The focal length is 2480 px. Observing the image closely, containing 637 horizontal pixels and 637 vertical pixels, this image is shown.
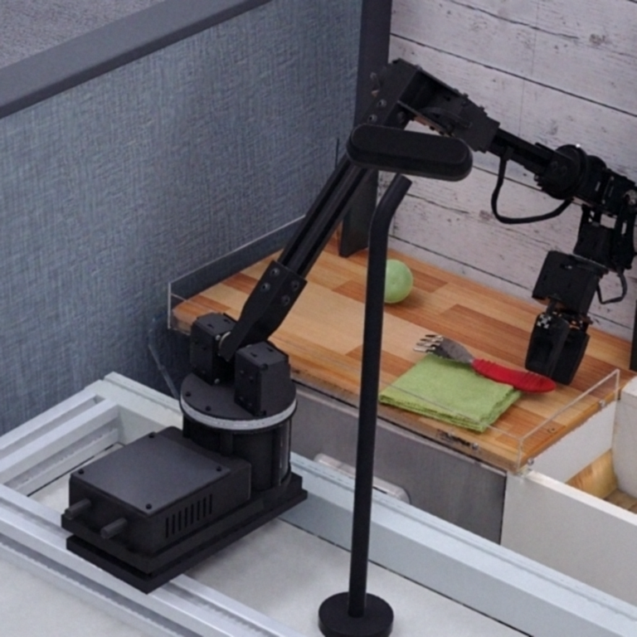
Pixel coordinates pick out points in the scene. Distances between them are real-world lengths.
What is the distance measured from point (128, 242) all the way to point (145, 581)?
46.9 centimetres

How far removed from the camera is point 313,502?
6.765 feet

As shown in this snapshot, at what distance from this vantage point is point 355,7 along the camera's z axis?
248.3 cm

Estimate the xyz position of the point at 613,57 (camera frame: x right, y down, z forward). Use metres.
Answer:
(0.261, -0.231, 2.192)

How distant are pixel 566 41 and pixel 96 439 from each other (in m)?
0.55

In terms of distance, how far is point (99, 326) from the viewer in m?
2.29

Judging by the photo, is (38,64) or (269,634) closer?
(269,634)

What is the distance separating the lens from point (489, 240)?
2359 millimetres

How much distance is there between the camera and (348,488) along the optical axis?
2.07 metres

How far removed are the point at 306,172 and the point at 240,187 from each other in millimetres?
106

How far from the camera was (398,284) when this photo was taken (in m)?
2.32

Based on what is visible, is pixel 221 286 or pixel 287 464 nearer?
pixel 287 464

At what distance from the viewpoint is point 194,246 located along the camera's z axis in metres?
2.38

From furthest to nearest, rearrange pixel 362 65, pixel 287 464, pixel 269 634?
pixel 362 65 > pixel 287 464 > pixel 269 634

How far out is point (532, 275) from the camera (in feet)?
7.68

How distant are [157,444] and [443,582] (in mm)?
257

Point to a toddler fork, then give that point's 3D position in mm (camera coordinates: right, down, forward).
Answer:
[449, 352], at (117, 31, 2222)

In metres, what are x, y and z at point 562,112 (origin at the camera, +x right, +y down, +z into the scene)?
(0.222, -0.187, 2.249)
